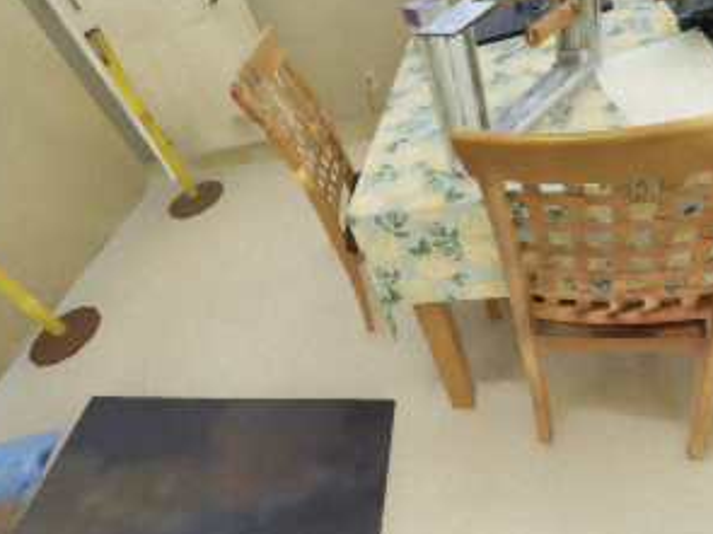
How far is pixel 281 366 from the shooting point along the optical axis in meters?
1.785

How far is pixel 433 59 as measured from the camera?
2.521 feet

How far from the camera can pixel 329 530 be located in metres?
1.294

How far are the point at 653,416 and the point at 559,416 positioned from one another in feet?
0.757

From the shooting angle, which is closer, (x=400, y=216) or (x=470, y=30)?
(x=470, y=30)

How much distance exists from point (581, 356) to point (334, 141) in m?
1.010

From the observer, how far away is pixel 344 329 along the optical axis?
1.807 m

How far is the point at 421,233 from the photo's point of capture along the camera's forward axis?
94.1 cm

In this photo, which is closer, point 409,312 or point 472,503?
point 472,503

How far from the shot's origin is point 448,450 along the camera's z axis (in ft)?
4.392

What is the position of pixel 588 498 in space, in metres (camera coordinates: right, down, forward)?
(0.558, 0.555, 1.128)

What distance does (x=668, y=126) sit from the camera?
525 mm

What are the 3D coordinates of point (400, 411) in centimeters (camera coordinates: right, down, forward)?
(13.8, 44.0, 148.0)

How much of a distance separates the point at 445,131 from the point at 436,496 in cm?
92.8

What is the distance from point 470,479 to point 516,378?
33.0cm

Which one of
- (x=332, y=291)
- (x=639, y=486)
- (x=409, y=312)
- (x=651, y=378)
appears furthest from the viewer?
(x=332, y=291)

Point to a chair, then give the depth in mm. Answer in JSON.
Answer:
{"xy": [704, 310], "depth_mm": 819}

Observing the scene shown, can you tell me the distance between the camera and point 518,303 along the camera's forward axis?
92.7cm
